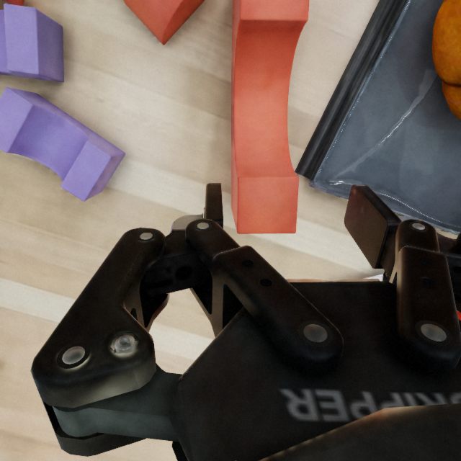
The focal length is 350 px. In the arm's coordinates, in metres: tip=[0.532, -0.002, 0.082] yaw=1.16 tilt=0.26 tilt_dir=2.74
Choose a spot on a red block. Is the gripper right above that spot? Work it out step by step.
Red block: pixel (271, 196)
Where the gripper would land: (271, 185)
Error right in the picture ≈ 0.001 m
Error up in the picture ≈ -0.006 m
Picture right, in the arm's axes = (cos(yaw), sin(yaw)) = (cos(1.16), sin(1.16)) = (0.399, 0.917)
Picture up, in the arm's axes = (-sin(yaw), cos(yaw)) = (-0.917, 0.399)
Move = error right × picture right + error up × picture up = 0.001 × (0.399, 0.917) + (-0.006) × (-0.917, 0.399) = (0.006, -0.001) m
Target = tip + move = (0.532, -0.002) + (0.006, -0.001) = (0.538, -0.003) m
Distance to move = √(0.006² + (-0.001)²) = 0.006 m
Lined up (within 0.02 m)? 0.006 < 0.02, so yes
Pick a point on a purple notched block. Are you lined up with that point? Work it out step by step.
Purple notched block: pixel (72, 140)
Where the gripper would land: (271, 185)
Error right in the picture ≈ -0.133 m
Error up in the picture ≈ 0.023 m
Picture right, in the arm's axes = (cos(yaw), sin(yaw)) = (cos(1.16), sin(1.16)) = (0.399, 0.917)
Picture up, in the arm's axes = (-sin(yaw), cos(yaw)) = (-0.917, 0.399)
Move = error right × picture right + error up × picture up = -0.133 × (0.399, 0.917) + 0.023 × (-0.917, 0.399) = (-0.074, -0.113) m
Target = tip + move = (0.532, -0.002) + (-0.074, -0.113) = (0.458, -0.115) m
Distance to move = √((-0.074)² + (-0.113)²) = 0.135 m
Lined up (within 0.02 m)? 0.135 ≥ 0.02, so no
